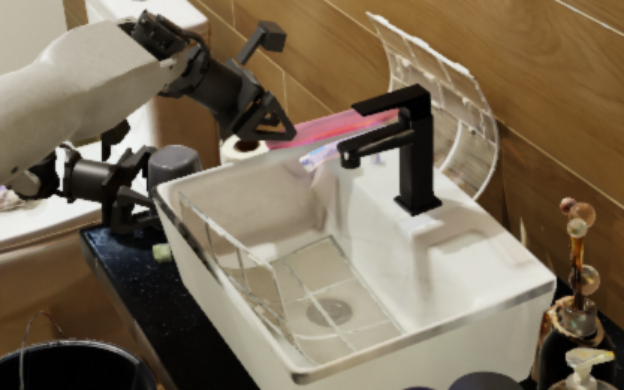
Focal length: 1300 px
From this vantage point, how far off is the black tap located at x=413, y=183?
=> 5.0 feet.
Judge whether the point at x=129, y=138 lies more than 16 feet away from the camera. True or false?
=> False.
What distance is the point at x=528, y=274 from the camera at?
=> 4.6 feet.
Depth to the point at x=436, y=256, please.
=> 4.8 feet.
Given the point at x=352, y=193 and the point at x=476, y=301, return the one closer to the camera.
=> The point at x=476, y=301.
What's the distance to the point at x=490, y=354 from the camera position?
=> 4.6 feet.
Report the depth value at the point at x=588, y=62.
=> 4.8 feet.
